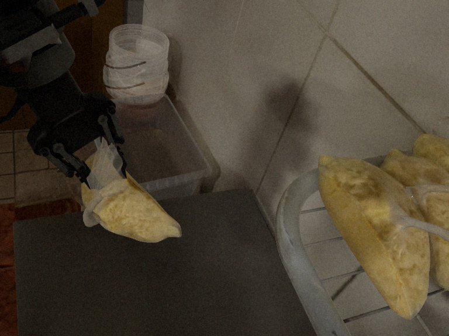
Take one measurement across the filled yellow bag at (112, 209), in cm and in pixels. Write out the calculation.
True size ≈ 7.7 cm
Opposite edges: (94, 225), (141, 186)
Size in the image = √((141 - 94)² + (225 - 186)²) = 61 px
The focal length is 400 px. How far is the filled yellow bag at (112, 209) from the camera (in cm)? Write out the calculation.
Depth = focal length × true size / size in the image = 400 × 7.7 / 61 = 50.5 cm
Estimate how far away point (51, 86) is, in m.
0.354
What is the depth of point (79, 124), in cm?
40.5
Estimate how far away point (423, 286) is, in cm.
31.3
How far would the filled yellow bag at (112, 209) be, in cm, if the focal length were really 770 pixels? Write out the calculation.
Depth = focal length × true size / size in the image = 770 × 7.7 / 61 = 97.2 cm
